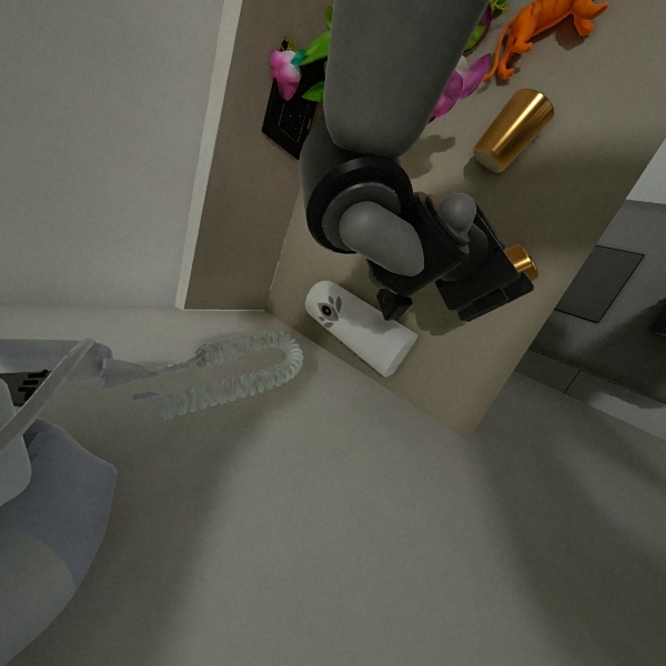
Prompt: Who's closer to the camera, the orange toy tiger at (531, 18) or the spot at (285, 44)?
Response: orange toy tiger at (531, 18)

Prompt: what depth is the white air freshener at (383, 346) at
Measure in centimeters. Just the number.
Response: 35.3

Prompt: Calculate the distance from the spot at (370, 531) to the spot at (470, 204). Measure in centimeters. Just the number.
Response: 23.6

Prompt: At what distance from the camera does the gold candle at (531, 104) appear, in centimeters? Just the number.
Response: 25.3

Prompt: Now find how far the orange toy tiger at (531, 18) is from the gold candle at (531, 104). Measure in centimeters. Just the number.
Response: 11.0

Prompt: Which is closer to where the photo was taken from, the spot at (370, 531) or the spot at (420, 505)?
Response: spot at (370, 531)

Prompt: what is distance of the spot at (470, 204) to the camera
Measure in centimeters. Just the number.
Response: 14.2

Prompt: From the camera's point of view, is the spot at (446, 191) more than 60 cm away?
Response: nope

